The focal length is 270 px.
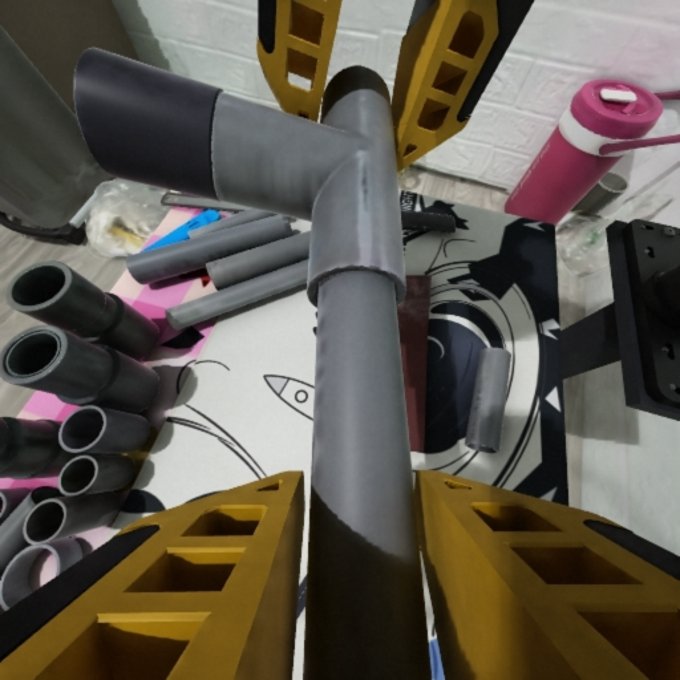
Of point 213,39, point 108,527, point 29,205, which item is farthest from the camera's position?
point 213,39

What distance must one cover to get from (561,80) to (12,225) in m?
1.181

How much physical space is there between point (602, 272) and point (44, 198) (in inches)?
46.61

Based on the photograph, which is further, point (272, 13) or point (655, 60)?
point (655, 60)

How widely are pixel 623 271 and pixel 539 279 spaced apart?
0.087m

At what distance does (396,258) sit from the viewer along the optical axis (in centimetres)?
8.3

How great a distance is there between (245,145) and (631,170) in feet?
2.992

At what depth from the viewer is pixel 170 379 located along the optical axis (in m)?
0.223

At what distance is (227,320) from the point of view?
0.243 metres

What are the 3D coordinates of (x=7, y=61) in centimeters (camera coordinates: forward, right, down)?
(47.2, -57.3, -47.9)

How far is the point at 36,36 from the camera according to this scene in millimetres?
546

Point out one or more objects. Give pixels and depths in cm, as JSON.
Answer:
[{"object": "pink water bottle", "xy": [557, 169], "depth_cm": 54.6}, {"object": "long grey pipe", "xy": [367, 437], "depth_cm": 6.1}]

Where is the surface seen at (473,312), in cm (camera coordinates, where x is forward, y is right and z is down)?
(25.4, 12.4, -2.5)

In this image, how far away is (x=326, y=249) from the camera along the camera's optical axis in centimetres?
8.3

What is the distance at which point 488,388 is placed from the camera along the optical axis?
0.669ft

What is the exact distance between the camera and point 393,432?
0.063 metres

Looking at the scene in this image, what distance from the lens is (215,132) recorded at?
8.4cm
